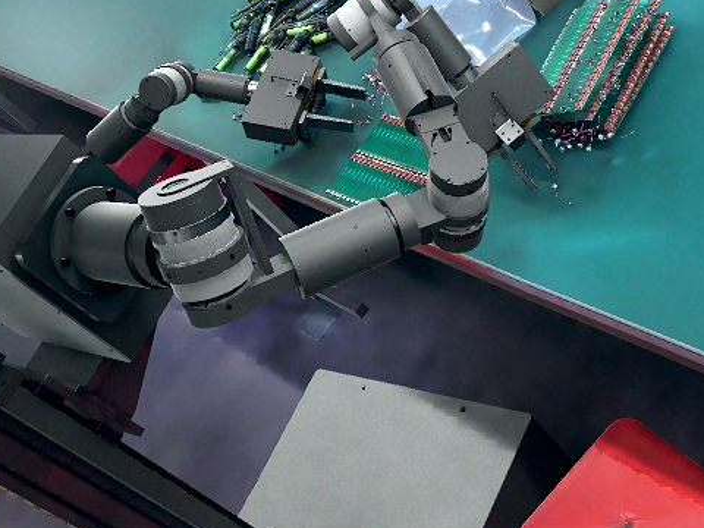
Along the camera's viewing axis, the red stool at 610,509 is one hundred forty-six centimetres out.
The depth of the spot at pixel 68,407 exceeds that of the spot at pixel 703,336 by twenty-six centimetres.
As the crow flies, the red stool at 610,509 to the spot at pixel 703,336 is thirty-nine centimetres.
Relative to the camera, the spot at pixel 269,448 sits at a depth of two hundred sixty-three centimetres.
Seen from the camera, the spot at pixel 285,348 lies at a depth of two hundred eighty-two centimetres.
